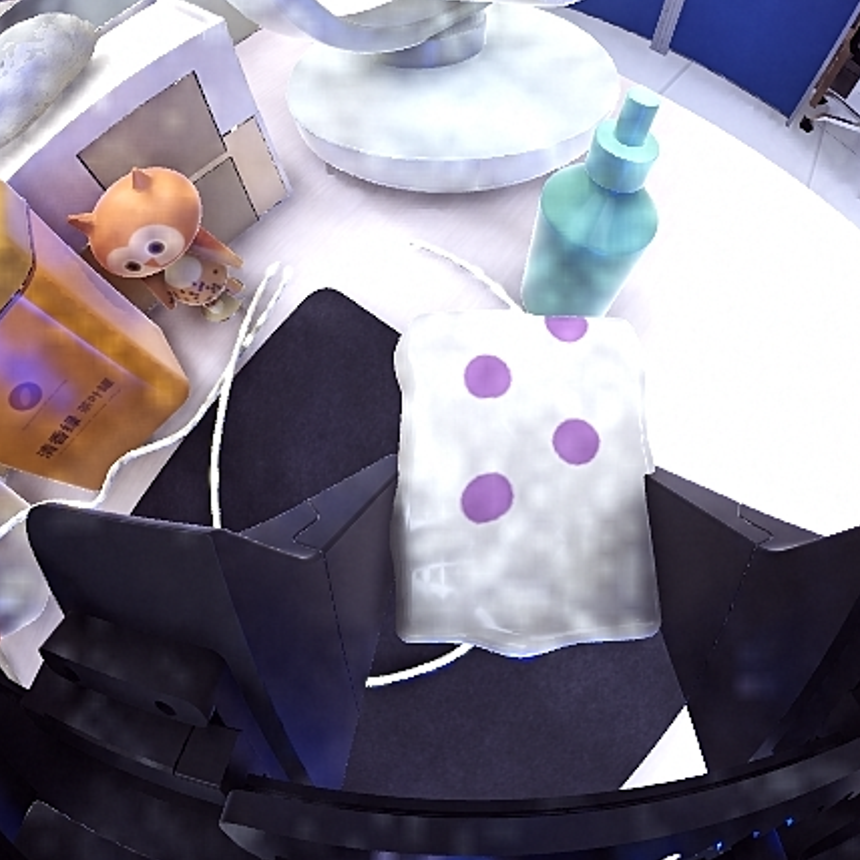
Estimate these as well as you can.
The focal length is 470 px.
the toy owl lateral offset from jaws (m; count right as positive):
-0.127
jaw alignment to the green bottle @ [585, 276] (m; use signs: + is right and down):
0.033, -0.042
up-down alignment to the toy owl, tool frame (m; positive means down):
-0.068
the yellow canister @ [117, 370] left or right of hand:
left
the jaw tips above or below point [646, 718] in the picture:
above
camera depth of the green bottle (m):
0.163
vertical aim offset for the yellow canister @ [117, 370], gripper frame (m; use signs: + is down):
-0.016
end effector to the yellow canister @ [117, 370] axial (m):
0.051
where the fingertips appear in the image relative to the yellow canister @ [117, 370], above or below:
below
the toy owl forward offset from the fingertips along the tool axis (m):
0.052
